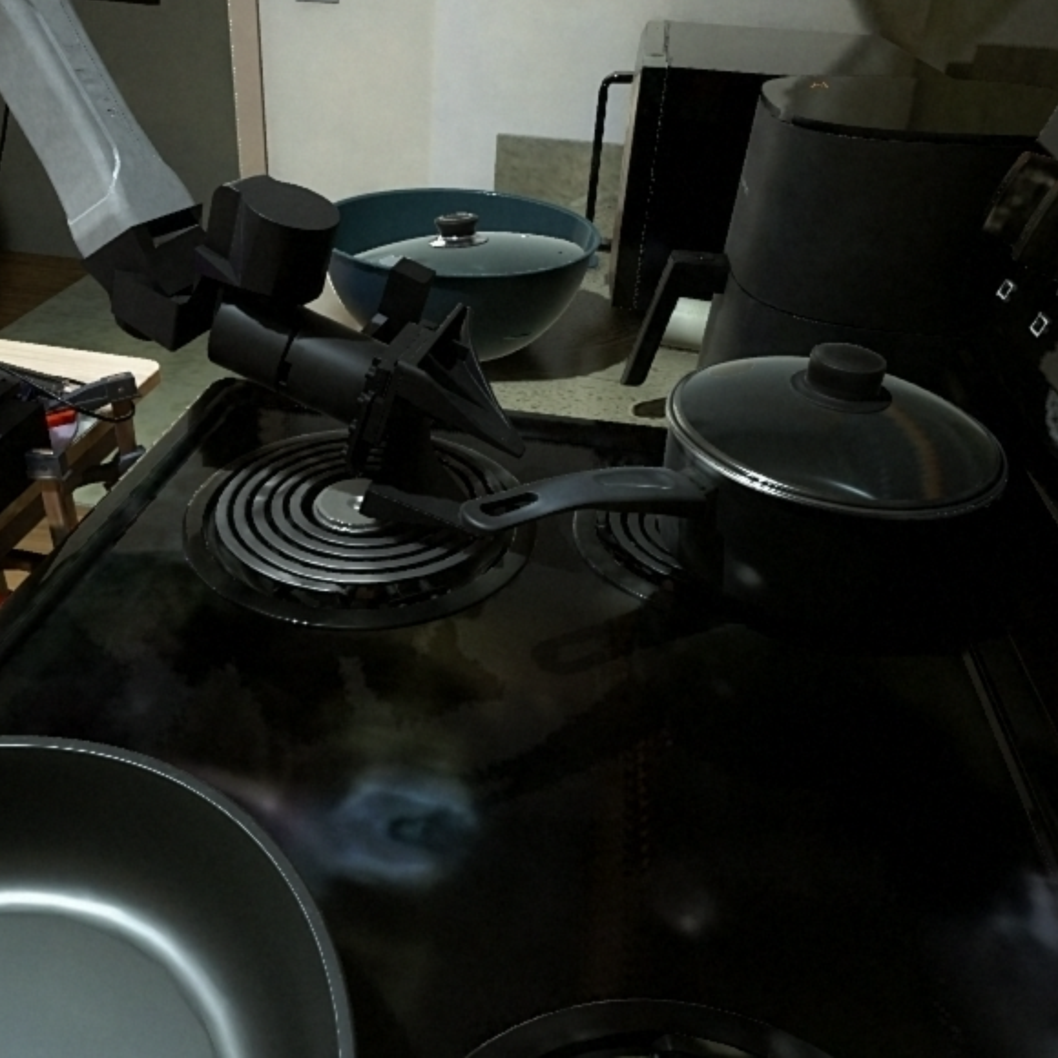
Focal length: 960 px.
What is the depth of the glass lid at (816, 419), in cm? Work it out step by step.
Physical span ≈ 19.1 cm
Edges: (675, 384), (1008, 467)
Apparent span = √((1008 − 675)² + (467 − 384)²) = 343 px
Distance from the camera = focal length × physical span ÷ apparent span = 960 × 19.1 ÷ 343 = 53.5 cm
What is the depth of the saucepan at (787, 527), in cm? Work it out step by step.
Physical span ≈ 24.4 cm
Edges: (538, 481), (966, 561)
Apparent span = √((966 − 538)² + (561 − 481)²) = 435 px
Distance from the camera = focal length × physical span ÷ apparent span = 960 × 24.4 ÷ 435 = 53.8 cm
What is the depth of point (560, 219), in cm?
105.8
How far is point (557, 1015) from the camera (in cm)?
36.0
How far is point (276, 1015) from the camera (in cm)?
32.8
